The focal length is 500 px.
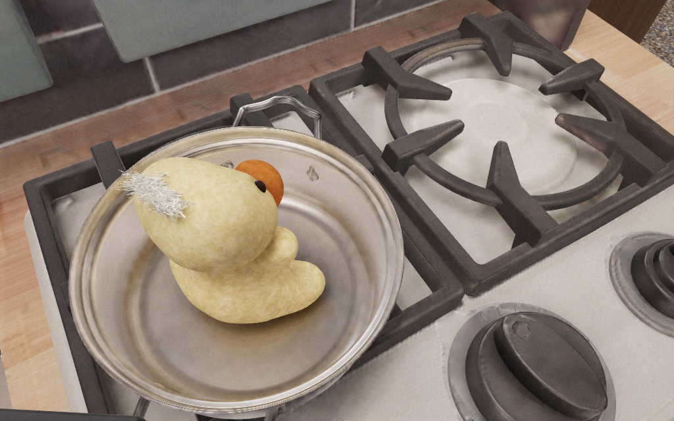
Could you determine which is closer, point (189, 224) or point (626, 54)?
point (189, 224)

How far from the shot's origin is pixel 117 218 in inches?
6.35

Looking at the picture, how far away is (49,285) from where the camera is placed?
196mm

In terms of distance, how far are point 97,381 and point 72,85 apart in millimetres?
154

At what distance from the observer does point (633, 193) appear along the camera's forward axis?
0.715 feet

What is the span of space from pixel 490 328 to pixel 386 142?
0.350ft

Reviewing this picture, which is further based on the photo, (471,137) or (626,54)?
(626,54)

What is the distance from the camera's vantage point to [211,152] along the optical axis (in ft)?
0.583

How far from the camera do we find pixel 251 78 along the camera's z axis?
289 millimetres

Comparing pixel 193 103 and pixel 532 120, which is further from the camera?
pixel 193 103

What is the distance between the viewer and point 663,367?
184 mm

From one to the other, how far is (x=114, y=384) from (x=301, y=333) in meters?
0.070

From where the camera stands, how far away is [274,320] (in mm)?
167

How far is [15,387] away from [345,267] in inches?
5.14

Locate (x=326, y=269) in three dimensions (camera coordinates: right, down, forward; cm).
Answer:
(-0.4, 2.1, 17.9)

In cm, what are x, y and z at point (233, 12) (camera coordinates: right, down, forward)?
(-4.8, -9.1, 22.9)

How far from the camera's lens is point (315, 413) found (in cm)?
17.1
